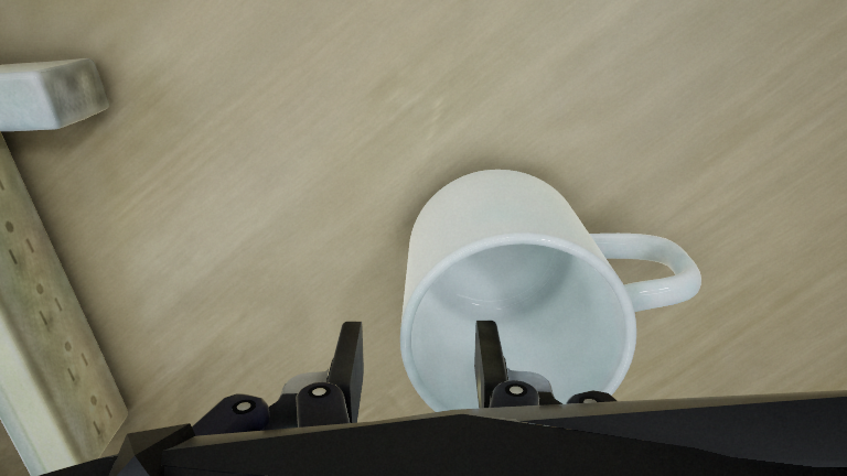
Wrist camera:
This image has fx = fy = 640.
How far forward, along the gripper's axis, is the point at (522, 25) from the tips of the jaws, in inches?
3.4 inches

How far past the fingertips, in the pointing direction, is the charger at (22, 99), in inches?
1.8 inches

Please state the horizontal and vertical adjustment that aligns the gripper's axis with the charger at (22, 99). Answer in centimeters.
left: 14.2 centimeters, then up: 7.5 centimeters

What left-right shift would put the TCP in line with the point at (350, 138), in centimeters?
left: 3.0 centimeters

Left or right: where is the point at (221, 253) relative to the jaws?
left

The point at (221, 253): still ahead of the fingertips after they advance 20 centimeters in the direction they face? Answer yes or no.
no

